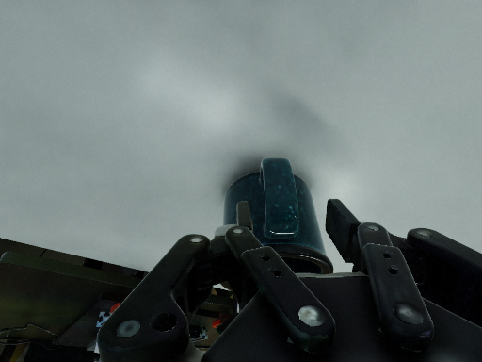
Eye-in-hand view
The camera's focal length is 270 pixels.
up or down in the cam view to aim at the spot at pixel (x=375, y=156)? Up.
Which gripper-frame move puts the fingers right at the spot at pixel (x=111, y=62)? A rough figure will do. 0.12m to the left, 0.09m up and 0.05m forward.
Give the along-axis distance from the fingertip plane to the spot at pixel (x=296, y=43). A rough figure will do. 0.04m.
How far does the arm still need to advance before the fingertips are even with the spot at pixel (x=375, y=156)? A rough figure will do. 0.09m.
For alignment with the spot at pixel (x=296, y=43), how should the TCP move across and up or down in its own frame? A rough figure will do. 0.01m to the right and 0.10m up.
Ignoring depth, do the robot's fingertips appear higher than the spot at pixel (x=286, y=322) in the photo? Yes.
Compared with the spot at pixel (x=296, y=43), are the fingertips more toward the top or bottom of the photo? Bottom.
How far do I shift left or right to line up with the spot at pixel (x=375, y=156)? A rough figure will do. 0.10m to the right.
